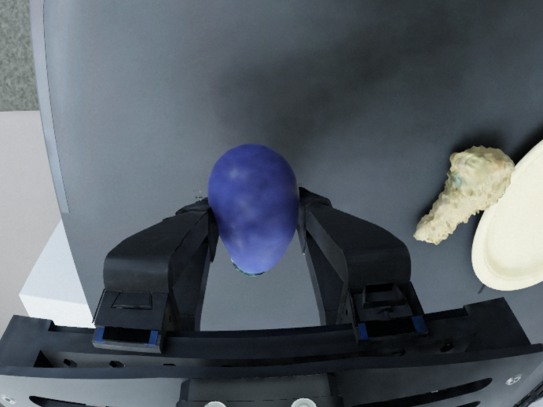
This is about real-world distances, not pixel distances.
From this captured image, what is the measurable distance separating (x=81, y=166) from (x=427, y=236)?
0.235 meters

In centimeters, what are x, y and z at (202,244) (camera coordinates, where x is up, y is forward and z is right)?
(-1.7, 14.4, -2.8)

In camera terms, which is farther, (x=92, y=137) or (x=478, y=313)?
(x=92, y=137)

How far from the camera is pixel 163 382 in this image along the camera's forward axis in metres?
0.060

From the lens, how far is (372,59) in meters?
0.186

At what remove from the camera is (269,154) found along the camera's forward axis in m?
0.141

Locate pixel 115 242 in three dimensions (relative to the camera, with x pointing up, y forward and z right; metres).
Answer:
(-0.028, 0.248, -0.113)

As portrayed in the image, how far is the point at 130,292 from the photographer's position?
9.3 cm

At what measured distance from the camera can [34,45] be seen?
16.3cm

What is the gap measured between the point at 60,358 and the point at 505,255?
0.340 m

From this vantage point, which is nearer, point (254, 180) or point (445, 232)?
point (254, 180)

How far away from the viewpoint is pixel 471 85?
0.196 m

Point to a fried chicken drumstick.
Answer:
(491, 180)

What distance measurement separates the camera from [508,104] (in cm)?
20.4

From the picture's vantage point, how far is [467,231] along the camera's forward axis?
265 millimetres

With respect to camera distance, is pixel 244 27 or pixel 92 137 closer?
pixel 244 27

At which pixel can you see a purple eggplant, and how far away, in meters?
(264, 178), 0.135 meters

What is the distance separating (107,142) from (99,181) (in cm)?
2.9

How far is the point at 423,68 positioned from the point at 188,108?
0.449 ft

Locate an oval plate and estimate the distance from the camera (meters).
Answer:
(519,239), 0.276 meters
